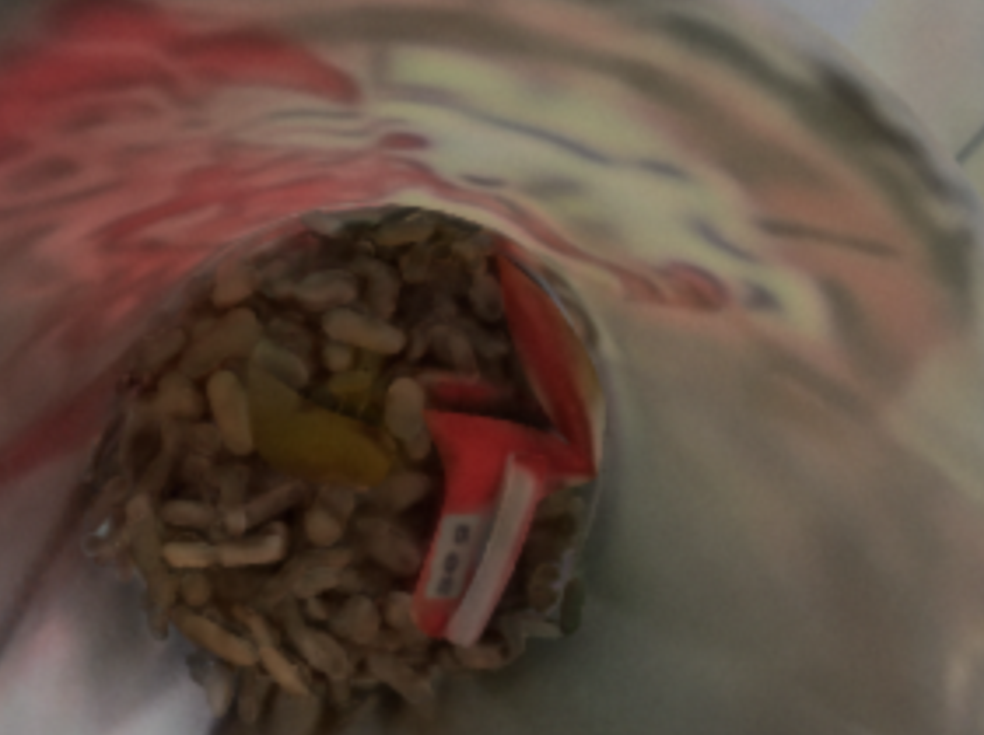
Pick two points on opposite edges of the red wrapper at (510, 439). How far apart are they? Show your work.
True size ~ 11.3 cm
Edge pixels: (416, 628), (569, 322)
Size in the image = sqrt((569 - 416)**2 + (628 - 322)**2) = 342 px
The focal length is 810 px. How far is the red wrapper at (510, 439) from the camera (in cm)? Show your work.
Distance from the camera = focal length * true size / size in the image = 810 * 11.3 / 342 = 26.8 cm
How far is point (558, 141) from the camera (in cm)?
14.0
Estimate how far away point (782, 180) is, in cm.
10.3
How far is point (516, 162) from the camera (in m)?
0.17
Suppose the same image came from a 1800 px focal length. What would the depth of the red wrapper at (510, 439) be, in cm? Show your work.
Distance from the camera = focal length * true size / size in the image = 1800 * 11.3 / 342 = 59.5 cm
